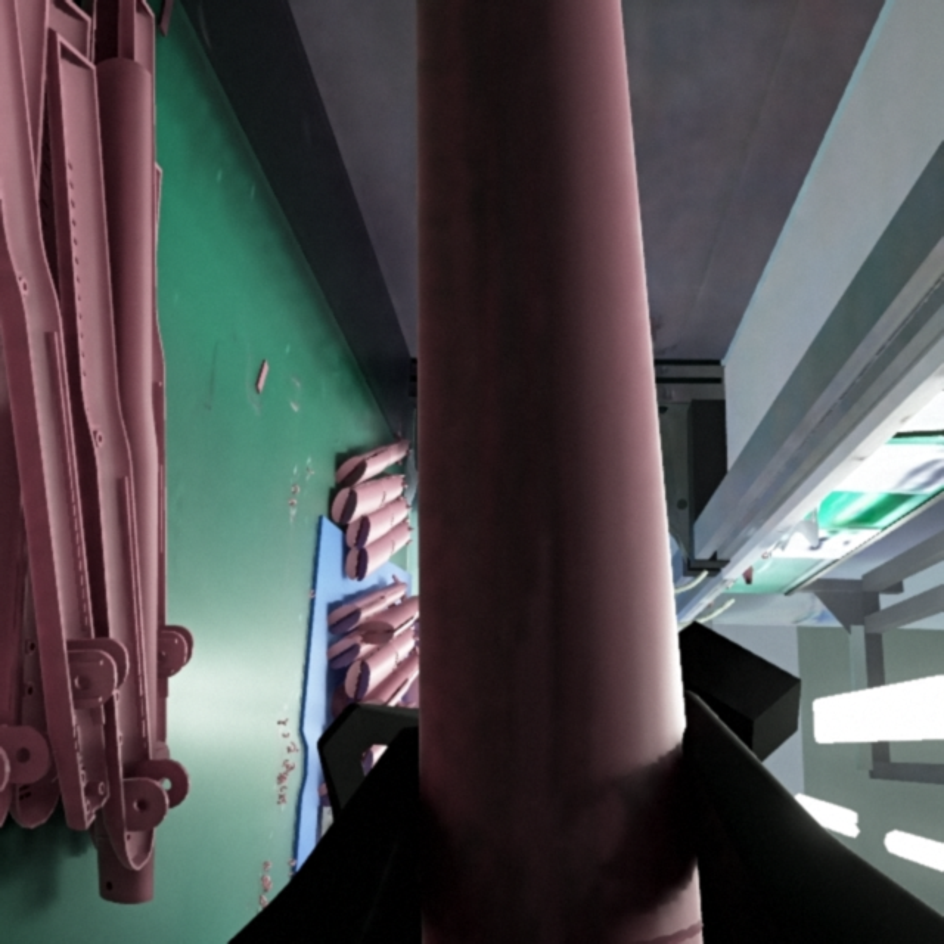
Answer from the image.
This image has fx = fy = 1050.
For the next grasp on the long pink trough @ (129, 151), shift left or shift right?
left
With 20 in more along my pointing direction, would I still be short of the long pink trough @ (129, 151)?
no
